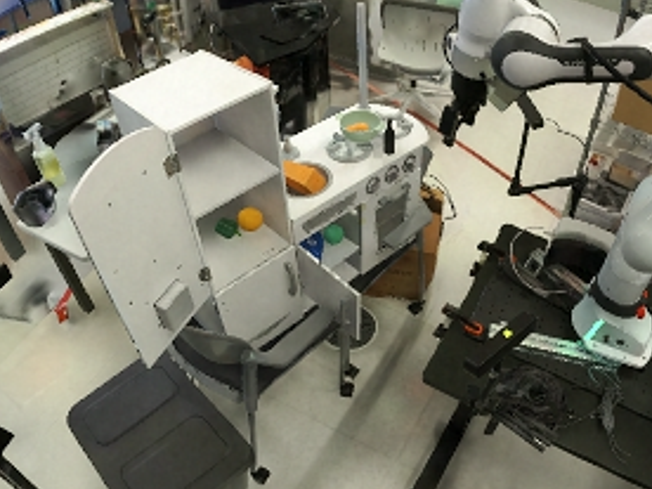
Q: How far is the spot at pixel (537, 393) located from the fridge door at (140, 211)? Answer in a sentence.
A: My estimate is 93 cm.
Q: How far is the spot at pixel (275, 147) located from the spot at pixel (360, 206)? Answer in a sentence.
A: The distance is about 40 cm.
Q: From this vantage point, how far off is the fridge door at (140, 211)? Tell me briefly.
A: 100 cm from the camera.
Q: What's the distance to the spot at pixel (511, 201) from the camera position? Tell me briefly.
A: Looks like 277 cm.
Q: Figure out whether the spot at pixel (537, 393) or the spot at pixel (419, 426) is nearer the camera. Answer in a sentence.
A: The spot at pixel (537, 393) is closest.
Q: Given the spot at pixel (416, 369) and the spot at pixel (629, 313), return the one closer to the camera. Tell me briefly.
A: The spot at pixel (629, 313).
